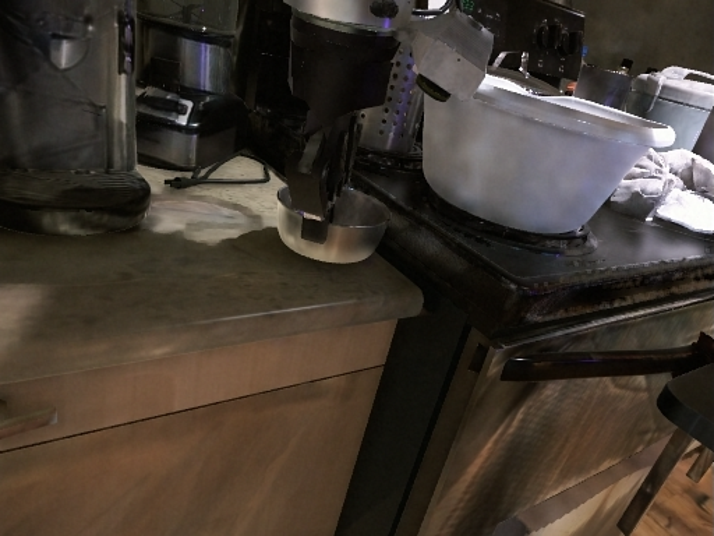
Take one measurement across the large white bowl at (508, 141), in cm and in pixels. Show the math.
True size ≈ 20.4 cm
Opposite edges: (422, 131), (620, 182)
Size in pixels = √((620 − 422)² + (182 − 131)²) = 204 px
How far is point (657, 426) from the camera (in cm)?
80.3
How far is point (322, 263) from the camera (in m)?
0.51
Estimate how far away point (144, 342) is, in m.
0.36
